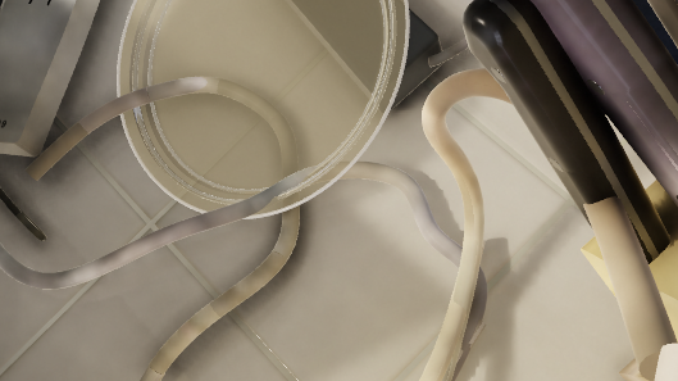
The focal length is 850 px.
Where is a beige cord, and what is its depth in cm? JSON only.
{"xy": [290, 217], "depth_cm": 42.3}
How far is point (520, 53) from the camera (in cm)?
16.9
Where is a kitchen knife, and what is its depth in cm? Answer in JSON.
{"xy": [508, 32], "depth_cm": 16.6}
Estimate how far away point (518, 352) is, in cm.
38.7
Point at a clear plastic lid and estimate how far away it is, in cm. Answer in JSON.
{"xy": [322, 59], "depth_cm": 42.9}
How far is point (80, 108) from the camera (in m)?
0.49
